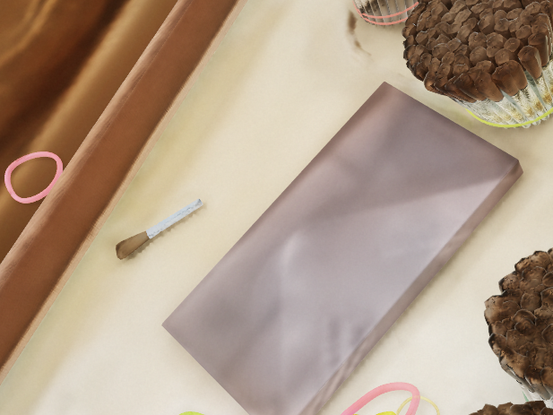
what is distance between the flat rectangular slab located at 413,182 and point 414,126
It's about 35 mm.
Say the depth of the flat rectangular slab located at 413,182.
488 mm from the camera.
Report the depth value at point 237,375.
Approximately 477 mm.
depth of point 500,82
It's 445 mm away.
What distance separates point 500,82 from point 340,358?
~152 mm
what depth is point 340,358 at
Estimated at 457 mm.
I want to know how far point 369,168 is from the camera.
I'd estimate 504 mm.
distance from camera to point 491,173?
470 mm or so.
